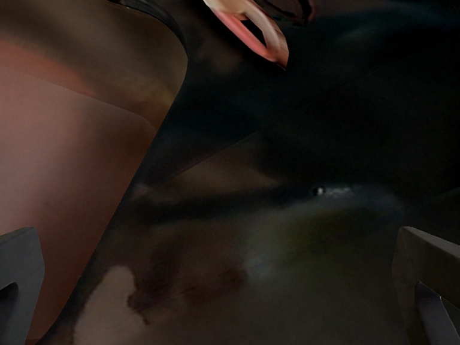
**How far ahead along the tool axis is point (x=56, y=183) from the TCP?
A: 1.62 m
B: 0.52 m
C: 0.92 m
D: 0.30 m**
D

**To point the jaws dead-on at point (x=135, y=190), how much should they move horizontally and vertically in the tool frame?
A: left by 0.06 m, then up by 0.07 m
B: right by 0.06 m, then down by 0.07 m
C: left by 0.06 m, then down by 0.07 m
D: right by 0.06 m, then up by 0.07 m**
C

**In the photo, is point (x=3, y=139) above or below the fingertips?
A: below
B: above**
B

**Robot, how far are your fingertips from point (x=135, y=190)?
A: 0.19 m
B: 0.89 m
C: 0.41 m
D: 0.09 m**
A

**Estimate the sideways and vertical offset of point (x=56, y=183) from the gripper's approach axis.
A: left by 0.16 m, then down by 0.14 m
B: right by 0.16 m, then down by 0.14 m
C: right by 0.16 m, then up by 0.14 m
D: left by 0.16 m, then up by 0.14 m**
A

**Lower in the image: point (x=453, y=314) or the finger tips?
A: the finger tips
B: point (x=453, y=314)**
B

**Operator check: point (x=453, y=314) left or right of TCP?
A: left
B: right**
B

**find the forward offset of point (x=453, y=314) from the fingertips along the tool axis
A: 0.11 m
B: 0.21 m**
A

